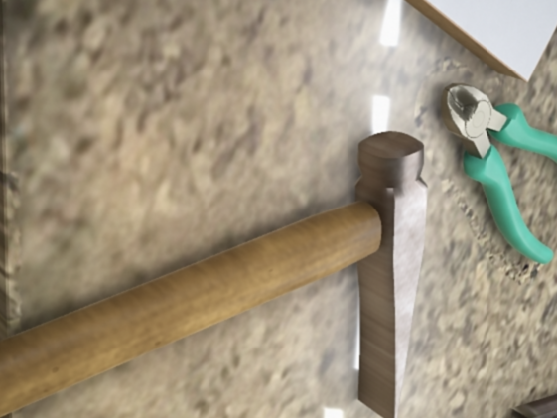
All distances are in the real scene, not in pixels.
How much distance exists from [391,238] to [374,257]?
0.016 metres

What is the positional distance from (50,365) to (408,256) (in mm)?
178

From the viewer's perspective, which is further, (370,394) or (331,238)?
(370,394)

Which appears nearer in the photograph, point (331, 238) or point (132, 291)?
point (132, 291)

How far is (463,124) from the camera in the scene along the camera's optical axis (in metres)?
0.447

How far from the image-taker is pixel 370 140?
417 mm

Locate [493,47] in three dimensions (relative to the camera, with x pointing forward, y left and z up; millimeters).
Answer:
(431, -97, 73)

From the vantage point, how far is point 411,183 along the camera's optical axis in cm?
41.7

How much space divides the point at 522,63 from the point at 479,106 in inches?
1.12

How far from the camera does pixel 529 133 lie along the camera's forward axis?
0.481 m

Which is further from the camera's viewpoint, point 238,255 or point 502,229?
point 502,229

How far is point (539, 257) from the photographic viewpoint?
1.747 ft

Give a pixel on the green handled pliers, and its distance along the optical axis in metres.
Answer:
[504, 120], 0.467 metres

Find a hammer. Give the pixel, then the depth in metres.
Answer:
(228, 284), 0.371 metres

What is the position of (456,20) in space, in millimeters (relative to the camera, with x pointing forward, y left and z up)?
(408, -76, 81)

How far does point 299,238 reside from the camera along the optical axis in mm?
392

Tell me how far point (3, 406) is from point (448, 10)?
0.242 meters

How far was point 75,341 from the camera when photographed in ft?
1.097

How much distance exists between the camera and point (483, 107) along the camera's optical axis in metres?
0.452
